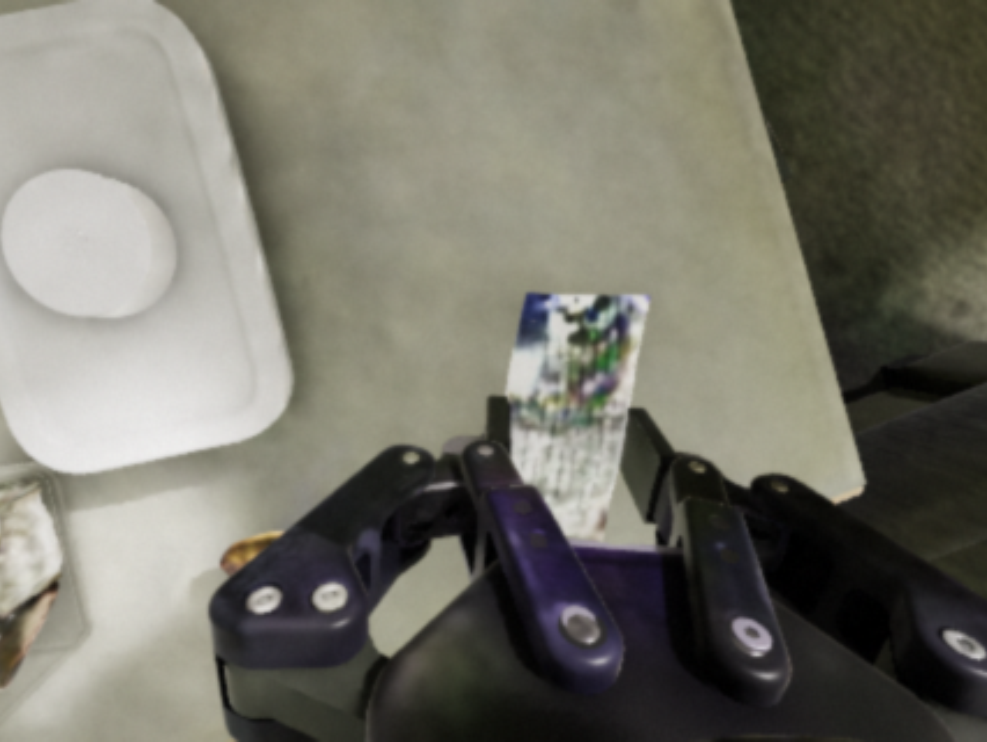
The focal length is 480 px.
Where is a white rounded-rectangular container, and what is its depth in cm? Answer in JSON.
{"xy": [70, 323], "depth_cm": 18.1}
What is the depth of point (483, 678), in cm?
6.7
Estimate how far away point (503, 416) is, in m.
0.15
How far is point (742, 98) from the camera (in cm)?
21.3
